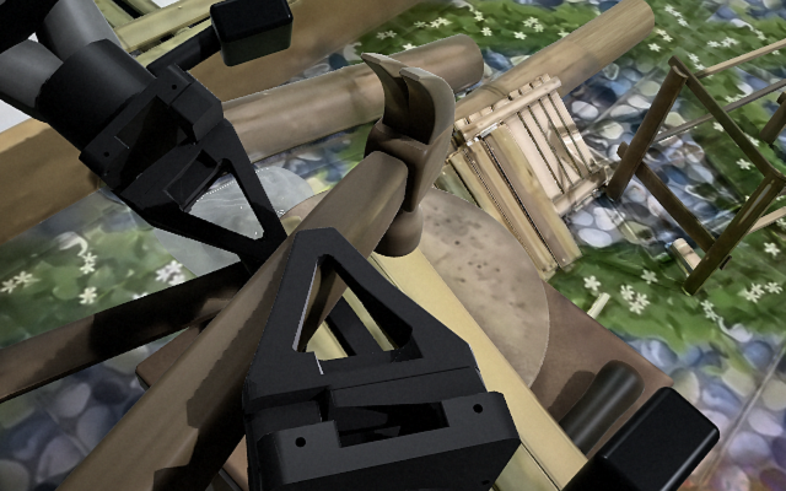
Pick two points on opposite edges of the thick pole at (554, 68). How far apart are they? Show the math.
True span ≈ 8.2 cm
Endpoints: (542, 48), (569, 93)
Apparent span = √((569 − 542)² + (93 − 48)²) = 52 px
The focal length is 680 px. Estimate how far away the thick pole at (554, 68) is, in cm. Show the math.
Distance = focal length × true span ÷ apparent span = 680 × 8.2 ÷ 52 = 107.2 cm
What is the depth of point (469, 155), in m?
0.901
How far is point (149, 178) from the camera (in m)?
0.350
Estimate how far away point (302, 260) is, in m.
0.232
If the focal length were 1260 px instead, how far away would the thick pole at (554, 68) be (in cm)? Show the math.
Distance = focal length × true span ÷ apparent span = 1260 × 8.2 ÷ 52 = 198.7 cm
